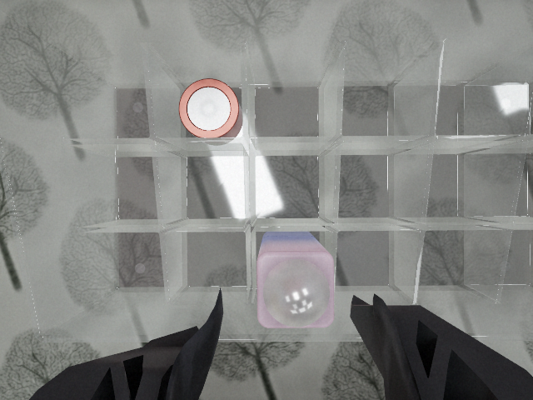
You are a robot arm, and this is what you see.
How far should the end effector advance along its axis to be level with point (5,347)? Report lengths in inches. About 2.8 inches along the axis.
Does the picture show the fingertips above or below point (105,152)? In the picture, the fingertips are below point (105,152).
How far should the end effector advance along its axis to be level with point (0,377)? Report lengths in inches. About 2.5 inches along the axis.
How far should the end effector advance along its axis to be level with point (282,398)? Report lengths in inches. About 2.3 inches along the axis.
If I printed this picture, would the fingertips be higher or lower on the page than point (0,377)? The fingertips are higher in the picture.
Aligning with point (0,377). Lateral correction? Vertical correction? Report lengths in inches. 4.6 inches to the left and 3.7 inches down in the gripper's own frame.
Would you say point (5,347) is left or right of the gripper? That's left.
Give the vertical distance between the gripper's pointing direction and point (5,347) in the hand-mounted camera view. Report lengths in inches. Looks like 3.3 inches down.
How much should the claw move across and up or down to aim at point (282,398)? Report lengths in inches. The move is 0.1 inches to the right and 4.0 inches down.
